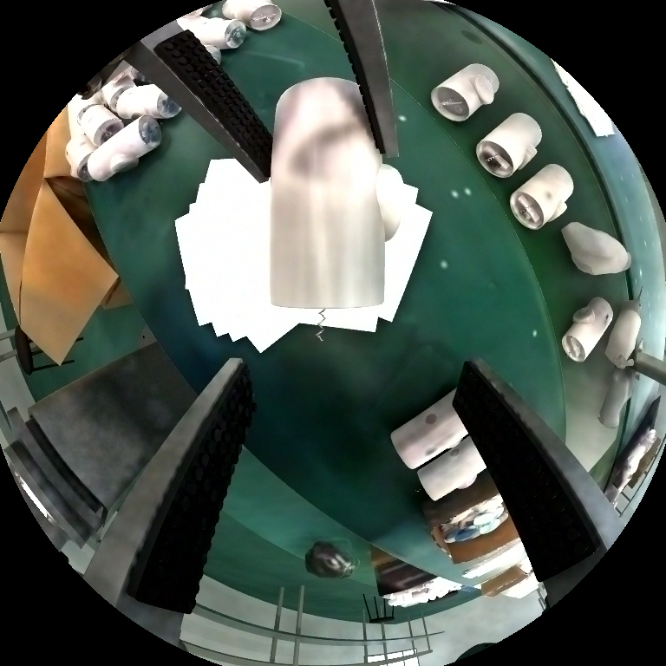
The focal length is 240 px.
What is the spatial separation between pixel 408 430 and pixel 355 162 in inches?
8.34

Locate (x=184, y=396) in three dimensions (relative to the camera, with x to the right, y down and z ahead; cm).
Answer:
(-22.8, 9.8, 31.4)

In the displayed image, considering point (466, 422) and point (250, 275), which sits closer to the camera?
point (466, 422)

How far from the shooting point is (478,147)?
162 millimetres

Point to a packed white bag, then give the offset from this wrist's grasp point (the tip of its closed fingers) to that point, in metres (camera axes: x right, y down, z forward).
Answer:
(590, 255), offset (0.267, -0.099, 0.056)

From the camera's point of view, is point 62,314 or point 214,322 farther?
point 62,314

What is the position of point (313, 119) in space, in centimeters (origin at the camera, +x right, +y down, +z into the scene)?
(-0.7, -7.2, 5.9)

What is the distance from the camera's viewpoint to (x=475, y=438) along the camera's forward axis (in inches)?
2.47

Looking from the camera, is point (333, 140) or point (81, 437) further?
point (81, 437)

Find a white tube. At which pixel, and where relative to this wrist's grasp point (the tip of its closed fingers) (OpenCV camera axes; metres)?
(459,107), offset (0.116, -0.239, 0.054)

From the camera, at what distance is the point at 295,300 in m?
0.075

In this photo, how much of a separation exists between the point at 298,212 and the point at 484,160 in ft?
0.813

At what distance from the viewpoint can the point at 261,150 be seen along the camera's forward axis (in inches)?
2.92

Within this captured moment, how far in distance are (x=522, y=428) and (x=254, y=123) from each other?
13.2 cm

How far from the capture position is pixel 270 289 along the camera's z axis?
0.278 feet

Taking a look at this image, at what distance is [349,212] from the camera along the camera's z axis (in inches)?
2.69

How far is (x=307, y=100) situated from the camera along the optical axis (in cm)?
5.7

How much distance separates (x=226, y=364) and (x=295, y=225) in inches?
1.94

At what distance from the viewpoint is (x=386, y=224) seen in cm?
8.1
